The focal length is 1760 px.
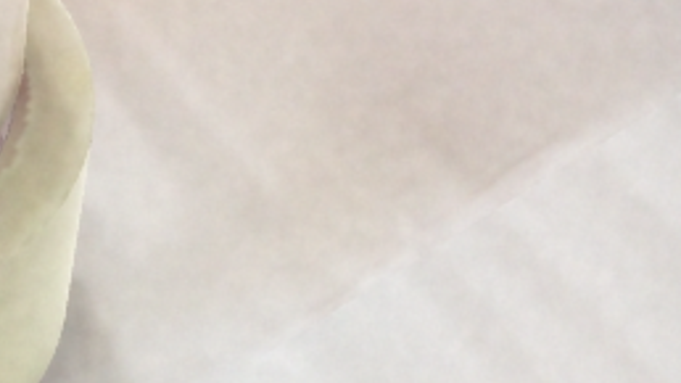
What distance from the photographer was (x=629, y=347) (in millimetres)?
424

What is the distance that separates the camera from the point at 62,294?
1.211ft

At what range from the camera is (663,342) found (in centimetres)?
42.6

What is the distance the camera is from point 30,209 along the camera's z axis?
32.7 cm

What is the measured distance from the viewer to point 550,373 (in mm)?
415

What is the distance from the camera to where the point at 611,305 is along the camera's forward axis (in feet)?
1.409

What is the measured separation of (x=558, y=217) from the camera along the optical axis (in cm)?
44.2

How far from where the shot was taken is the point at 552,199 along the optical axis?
0.445 metres
